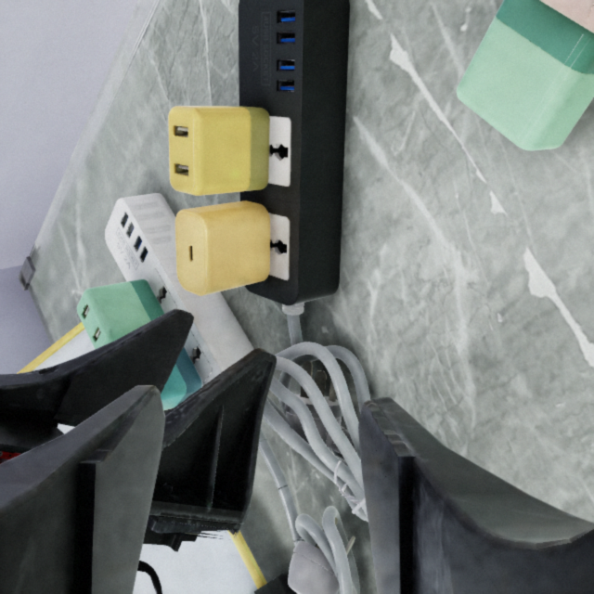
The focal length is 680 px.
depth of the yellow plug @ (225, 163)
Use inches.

Roughly 12.9 inches.

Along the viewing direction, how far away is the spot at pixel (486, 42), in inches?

9.6 inches.

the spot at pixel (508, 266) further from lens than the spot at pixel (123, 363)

no

